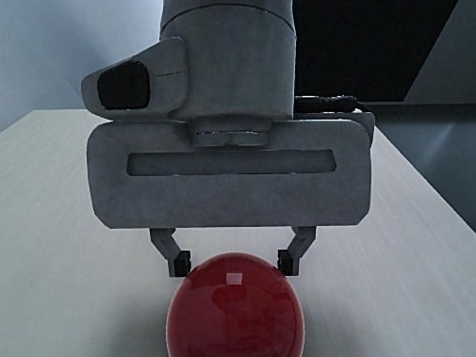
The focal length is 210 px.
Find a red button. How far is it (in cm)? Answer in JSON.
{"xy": [238, 347], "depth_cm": 10.5}
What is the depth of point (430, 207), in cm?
25.9
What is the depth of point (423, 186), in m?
0.285
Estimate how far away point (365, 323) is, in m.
0.174
